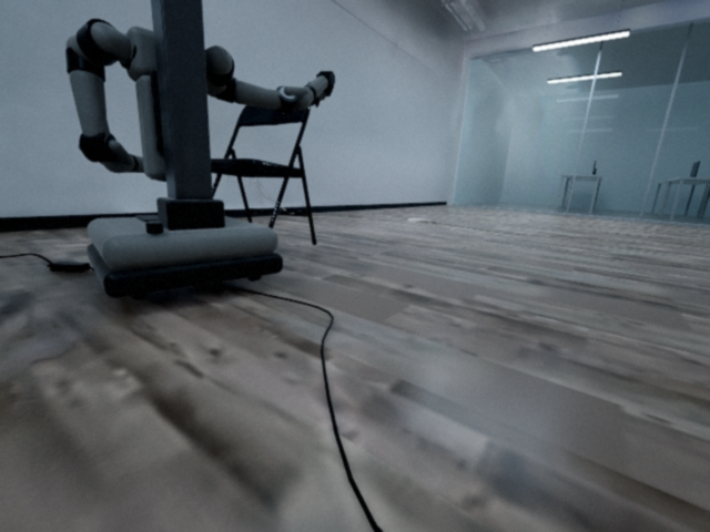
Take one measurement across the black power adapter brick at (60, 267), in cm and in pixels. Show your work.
True span ~ 14.7 cm
Endpoints: (46, 267), (87, 267)
Span in pixels = 87 - 46 = 41 px
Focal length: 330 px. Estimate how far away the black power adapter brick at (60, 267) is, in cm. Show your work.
Distance = focal length * true span / span in pixels = 330 * 14.7 / 41 = 118.3 cm
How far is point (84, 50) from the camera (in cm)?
88.3
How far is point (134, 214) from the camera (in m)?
2.323
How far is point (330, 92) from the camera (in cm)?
152.7
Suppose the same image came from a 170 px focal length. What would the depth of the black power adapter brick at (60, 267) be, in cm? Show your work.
Distance = focal length * true span / span in pixels = 170 * 14.7 / 41 = 61.0 cm
